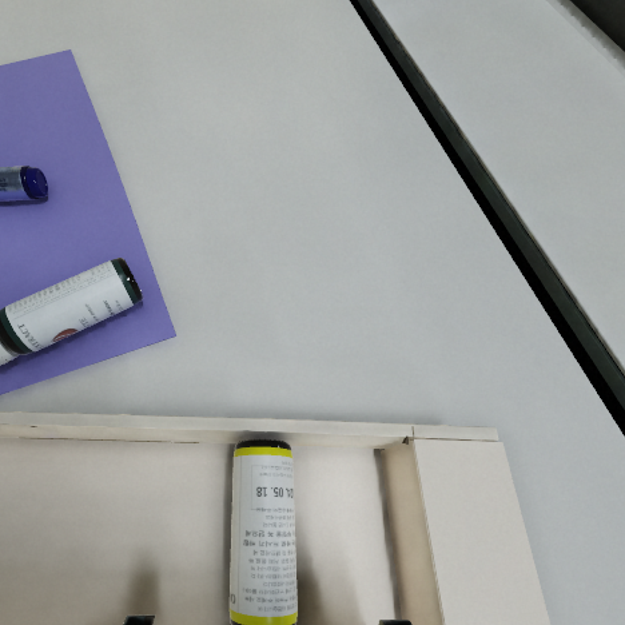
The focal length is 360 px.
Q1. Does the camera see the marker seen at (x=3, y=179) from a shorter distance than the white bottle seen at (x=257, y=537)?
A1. no

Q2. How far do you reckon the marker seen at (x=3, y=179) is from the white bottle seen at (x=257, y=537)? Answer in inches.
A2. 8.9 inches

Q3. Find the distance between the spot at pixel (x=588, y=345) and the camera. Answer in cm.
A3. 22.5 centimetres

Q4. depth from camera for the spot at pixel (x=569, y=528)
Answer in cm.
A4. 16.3 centimetres

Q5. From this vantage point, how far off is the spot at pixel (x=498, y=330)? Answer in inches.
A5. 8.2 inches

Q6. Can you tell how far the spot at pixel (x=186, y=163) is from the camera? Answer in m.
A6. 0.232 metres

